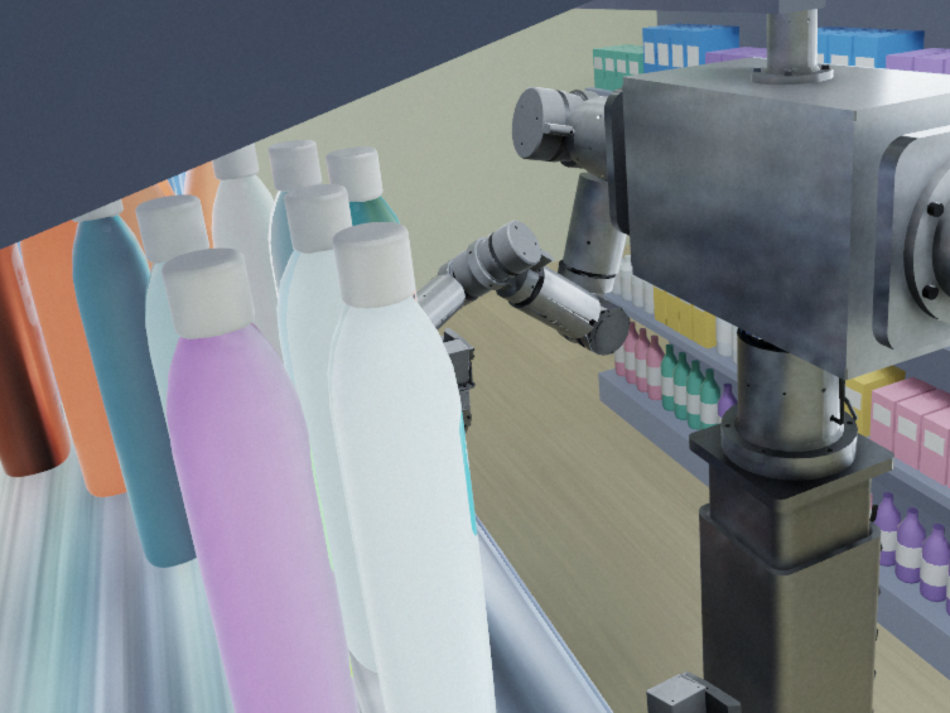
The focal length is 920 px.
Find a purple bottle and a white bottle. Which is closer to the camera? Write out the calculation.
Purple bottle: at (261, 495), depth ≈ 28.4 cm
White bottle: at (438, 621), depth ≈ 32.4 cm
Compare the depths: 28.4 < 32.4
Answer: purple bottle
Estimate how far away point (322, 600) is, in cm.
30.6
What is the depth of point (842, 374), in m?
0.729
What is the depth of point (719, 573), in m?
0.991
